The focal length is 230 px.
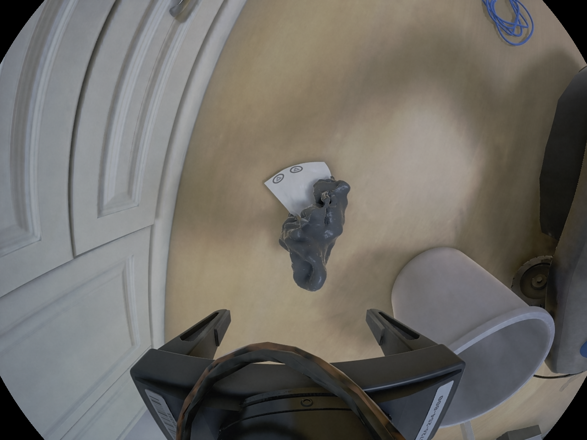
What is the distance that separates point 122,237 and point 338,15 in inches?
21.20

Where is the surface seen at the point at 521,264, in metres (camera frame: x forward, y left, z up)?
(0.321, -0.507, -0.098)

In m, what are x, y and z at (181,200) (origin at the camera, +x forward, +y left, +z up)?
(0.448, 0.239, 0.041)

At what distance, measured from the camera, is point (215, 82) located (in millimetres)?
368

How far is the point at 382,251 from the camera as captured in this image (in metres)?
0.386

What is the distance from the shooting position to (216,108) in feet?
1.251

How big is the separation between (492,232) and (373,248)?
255mm

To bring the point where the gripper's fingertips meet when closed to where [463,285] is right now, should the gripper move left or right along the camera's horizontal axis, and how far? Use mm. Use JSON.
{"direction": "right", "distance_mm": 212}

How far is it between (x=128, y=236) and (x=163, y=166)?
0.477ft

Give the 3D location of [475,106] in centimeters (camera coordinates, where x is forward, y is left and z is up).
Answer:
(28.0, -32.4, 20.2)

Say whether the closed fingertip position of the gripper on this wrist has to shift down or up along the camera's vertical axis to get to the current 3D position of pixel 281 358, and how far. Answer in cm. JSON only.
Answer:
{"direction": "up", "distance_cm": 3.9}

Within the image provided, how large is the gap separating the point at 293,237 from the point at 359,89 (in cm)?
26.8

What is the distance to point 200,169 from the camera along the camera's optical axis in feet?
1.376

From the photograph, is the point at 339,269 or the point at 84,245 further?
the point at 339,269

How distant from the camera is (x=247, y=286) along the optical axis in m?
0.465

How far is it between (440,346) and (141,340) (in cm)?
64.4

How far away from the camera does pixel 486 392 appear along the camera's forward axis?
192mm

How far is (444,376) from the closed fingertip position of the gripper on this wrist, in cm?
10.4

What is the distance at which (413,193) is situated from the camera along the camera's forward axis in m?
0.349

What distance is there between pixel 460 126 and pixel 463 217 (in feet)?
0.536

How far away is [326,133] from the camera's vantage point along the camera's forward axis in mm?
356

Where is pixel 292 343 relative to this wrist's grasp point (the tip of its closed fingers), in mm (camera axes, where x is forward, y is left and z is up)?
(342, 7, -223)

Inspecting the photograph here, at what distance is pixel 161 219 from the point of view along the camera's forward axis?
0.427 metres

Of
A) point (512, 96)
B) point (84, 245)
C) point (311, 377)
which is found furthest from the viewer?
point (512, 96)

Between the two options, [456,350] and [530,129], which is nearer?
[456,350]

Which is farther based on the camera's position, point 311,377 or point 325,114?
point 325,114

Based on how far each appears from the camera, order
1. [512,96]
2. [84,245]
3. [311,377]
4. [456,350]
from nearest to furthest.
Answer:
1. [311,377]
2. [456,350]
3. [84,245]
4. [512,96]
